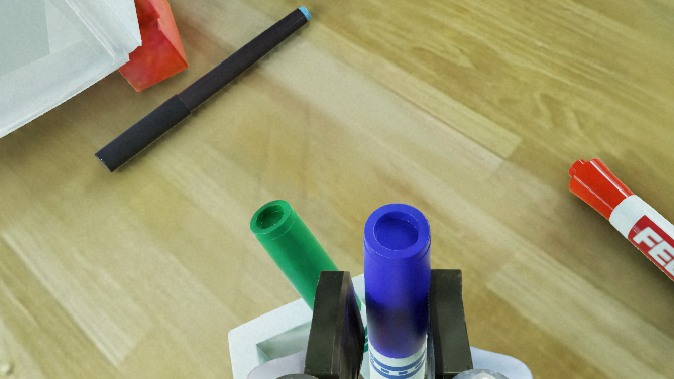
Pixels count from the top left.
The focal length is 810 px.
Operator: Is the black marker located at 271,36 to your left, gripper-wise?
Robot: Yes
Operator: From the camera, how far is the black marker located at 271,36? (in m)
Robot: 0.447
